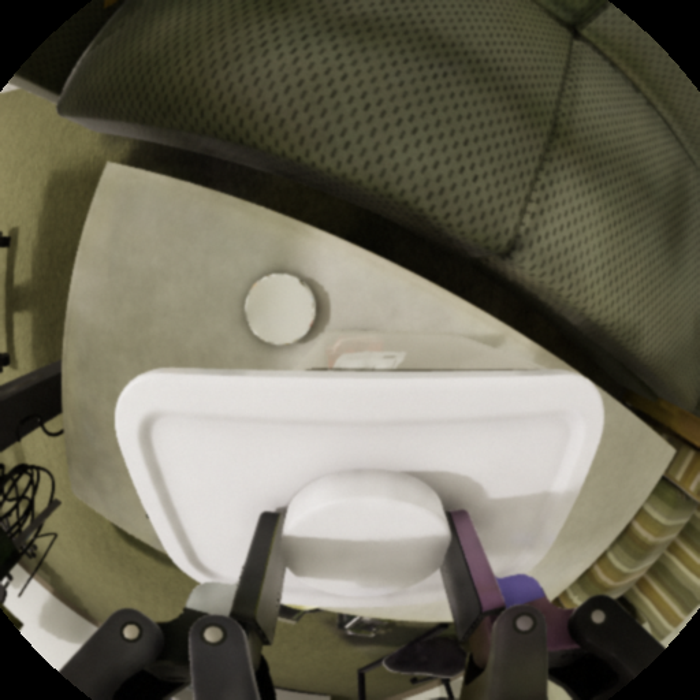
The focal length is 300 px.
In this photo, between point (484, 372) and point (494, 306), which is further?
point (494, 306)

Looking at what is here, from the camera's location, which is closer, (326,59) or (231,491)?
(231,491)

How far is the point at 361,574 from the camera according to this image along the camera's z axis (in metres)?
0.075

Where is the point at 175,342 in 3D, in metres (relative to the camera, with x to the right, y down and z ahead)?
(-0.181, -0.008, 0.275)

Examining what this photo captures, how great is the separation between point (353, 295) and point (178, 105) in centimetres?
33.3

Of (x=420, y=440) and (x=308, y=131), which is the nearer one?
(x=420, y=440)

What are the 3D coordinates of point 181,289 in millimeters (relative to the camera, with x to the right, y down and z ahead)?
(-168, -61, 262)

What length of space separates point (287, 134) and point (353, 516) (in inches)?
13.67

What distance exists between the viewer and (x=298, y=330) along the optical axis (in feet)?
0.862

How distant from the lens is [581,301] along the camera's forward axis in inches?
13.27

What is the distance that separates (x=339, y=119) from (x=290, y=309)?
0.215 metres

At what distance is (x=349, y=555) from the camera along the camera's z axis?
7.2 centimetres

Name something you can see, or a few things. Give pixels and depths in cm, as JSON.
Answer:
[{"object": "round disc", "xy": [271, 312], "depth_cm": 25.8}]

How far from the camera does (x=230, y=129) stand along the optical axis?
26.5 centimetres

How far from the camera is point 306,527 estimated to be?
68mm

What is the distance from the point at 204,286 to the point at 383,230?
1.682 feet

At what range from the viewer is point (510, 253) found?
0.337 meters

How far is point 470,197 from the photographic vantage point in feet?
0.977
